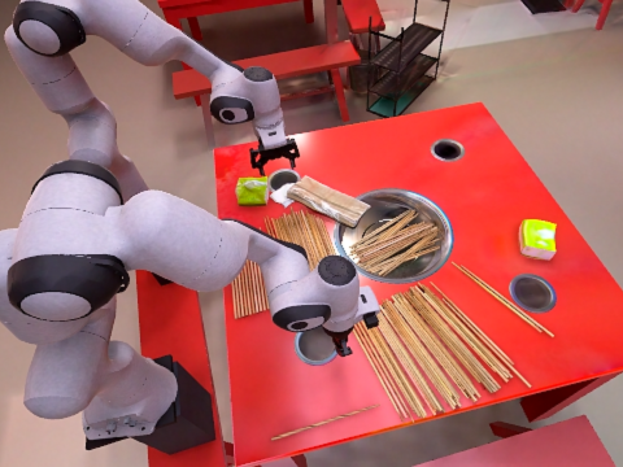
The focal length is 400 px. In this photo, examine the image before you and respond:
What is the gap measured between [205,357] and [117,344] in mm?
587

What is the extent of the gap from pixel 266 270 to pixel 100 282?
0.357 metres

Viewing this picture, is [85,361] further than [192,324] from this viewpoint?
No

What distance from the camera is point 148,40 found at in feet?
2.891

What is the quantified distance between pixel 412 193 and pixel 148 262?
1.012m

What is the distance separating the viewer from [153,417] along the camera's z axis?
96.4 cm

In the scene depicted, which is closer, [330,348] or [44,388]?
[44,388]

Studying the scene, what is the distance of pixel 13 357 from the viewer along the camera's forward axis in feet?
6.351

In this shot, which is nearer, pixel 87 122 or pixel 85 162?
pixel 85 162

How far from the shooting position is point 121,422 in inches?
37.69

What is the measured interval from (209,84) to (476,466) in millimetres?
2247

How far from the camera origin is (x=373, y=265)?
126.0cm

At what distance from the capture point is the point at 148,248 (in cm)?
50.7

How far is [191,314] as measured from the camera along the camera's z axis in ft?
4.990

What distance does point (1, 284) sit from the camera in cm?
51.8

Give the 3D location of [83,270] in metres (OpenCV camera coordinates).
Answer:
(-0.252, 0.041, 0.464)

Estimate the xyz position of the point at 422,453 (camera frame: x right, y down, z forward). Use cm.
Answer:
(42.9, 84.6, 153.7)
